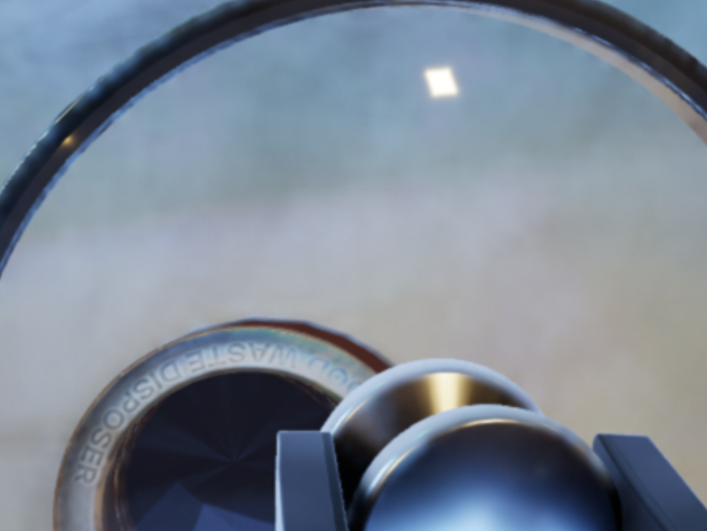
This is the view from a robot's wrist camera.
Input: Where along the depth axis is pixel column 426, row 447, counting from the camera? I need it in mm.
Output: ~150 millimeters
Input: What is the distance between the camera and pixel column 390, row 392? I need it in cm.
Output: ~17 centimeters
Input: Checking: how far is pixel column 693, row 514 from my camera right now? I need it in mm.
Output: ~148 millimeters
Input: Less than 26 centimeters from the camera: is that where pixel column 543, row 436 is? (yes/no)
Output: yes
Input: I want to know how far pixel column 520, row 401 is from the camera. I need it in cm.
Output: ~18 centimeters
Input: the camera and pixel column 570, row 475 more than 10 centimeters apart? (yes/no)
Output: yes
